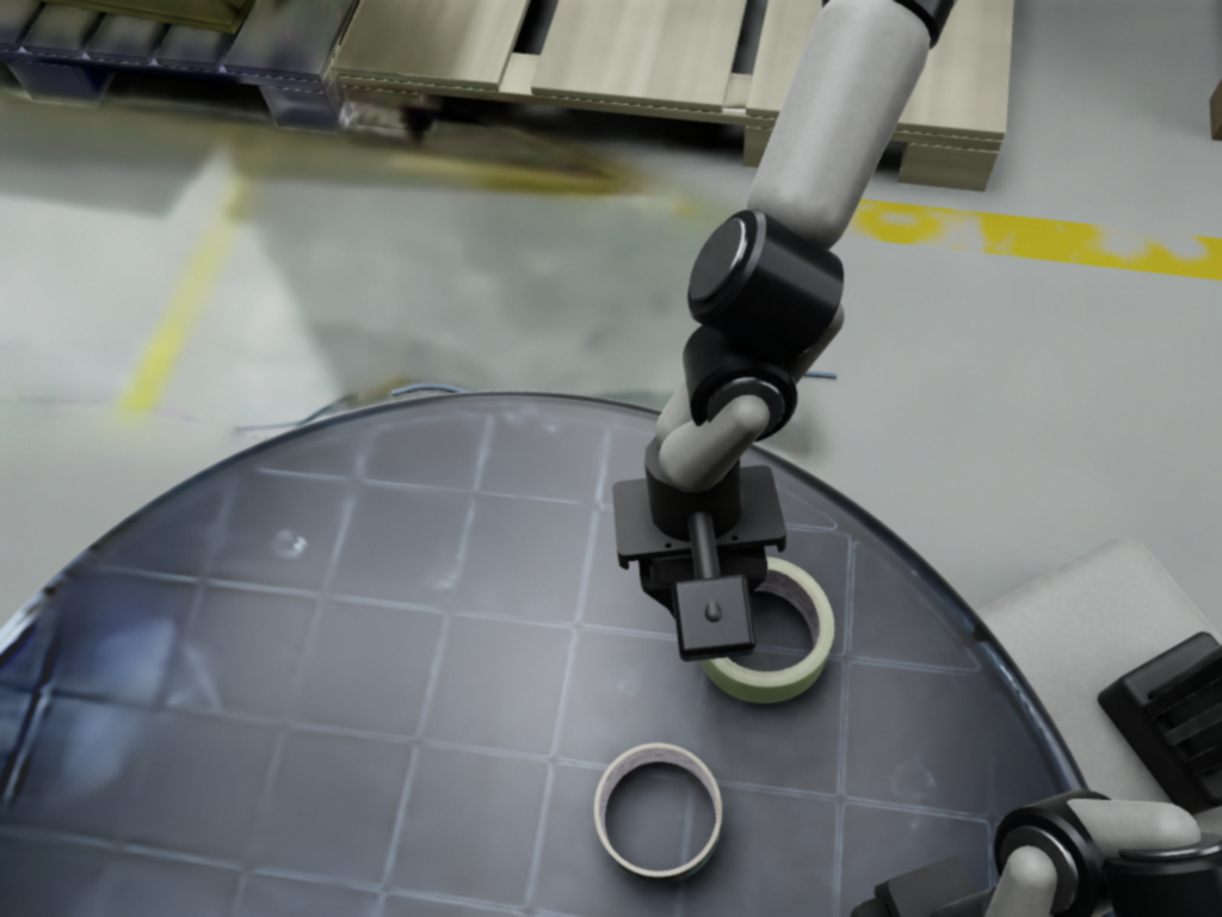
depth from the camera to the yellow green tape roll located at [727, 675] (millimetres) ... 729
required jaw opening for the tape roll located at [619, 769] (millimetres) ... 85
